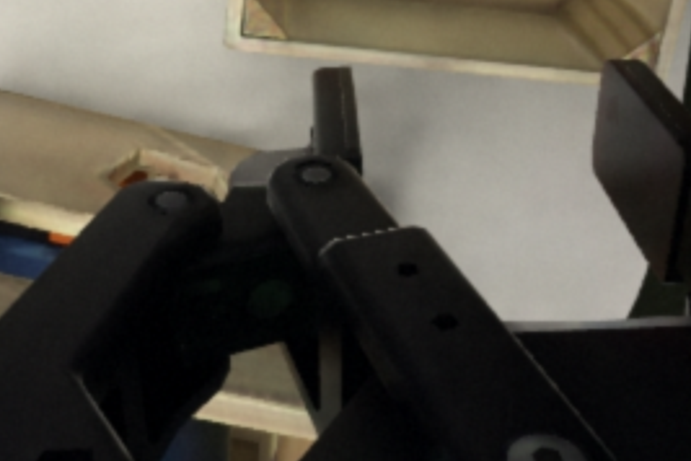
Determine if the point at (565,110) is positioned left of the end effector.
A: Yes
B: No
B

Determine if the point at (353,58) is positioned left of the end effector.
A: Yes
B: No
A

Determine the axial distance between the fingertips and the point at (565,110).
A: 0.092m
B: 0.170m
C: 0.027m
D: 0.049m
B

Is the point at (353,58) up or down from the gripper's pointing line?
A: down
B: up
A

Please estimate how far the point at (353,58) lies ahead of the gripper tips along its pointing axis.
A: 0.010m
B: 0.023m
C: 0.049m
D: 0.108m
D

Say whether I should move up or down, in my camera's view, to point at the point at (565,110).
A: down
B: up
A

